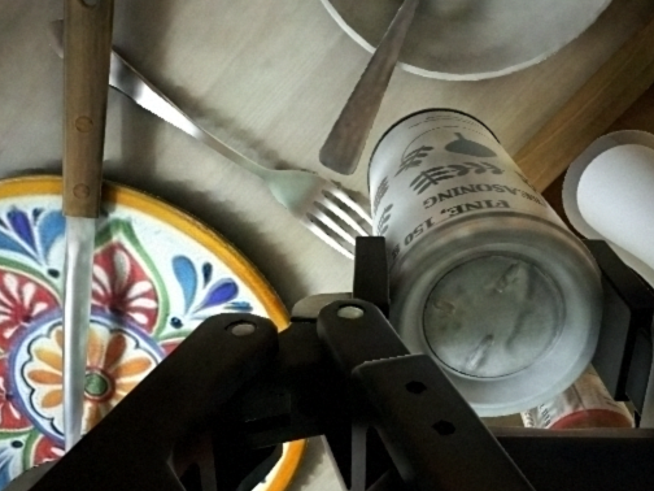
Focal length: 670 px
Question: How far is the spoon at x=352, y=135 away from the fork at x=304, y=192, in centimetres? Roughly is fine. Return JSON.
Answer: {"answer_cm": 9}

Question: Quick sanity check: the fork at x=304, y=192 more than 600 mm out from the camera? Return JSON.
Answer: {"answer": false}

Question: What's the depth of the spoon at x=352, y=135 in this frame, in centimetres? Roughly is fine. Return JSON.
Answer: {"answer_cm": 28}

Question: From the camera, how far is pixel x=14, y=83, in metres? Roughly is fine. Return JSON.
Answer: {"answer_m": 0.36}

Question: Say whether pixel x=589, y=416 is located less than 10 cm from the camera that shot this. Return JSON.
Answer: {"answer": false}

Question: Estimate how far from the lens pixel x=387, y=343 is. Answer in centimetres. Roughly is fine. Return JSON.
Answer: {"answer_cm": 11}

